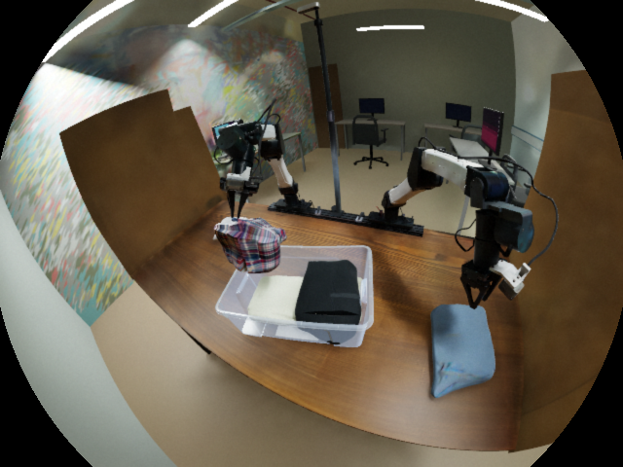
Need depth of the spot at (x=215, y=343) from the camera. Use centimetres. Round it. 56
What distance separates the clear plastic container at (x=233, y=296) from the camera? Use centimetres. Round it. 58
Is the separation between the folded blue cloth at (x=459, y=337) and the camera under 80 centimetres? yes
What's the camera's distance to the spot at (x=394, y=427)? Use centimetres. Round it. 32
quick q: the spot at (x=324, y=58) under 30 centimetres from the cam? no
